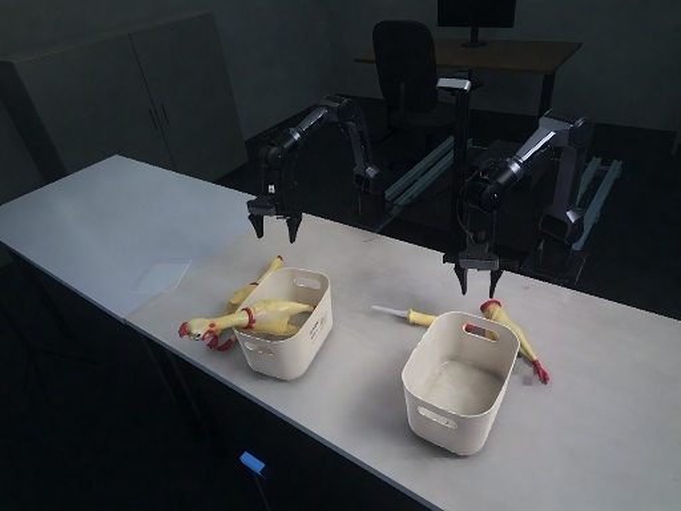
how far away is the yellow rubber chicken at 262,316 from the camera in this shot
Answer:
I'd say 1.05 m.
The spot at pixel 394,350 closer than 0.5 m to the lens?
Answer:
no
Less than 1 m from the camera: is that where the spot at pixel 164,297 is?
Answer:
no
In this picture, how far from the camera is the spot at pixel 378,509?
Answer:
1.54 m or so.
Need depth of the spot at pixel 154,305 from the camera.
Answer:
1.36 m, roughly.
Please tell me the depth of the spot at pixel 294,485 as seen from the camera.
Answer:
Its depth is about 1.64 m.
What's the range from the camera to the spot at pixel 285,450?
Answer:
Approximately 1.75 m.
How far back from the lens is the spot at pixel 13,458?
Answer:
Roughly 1.85 m.
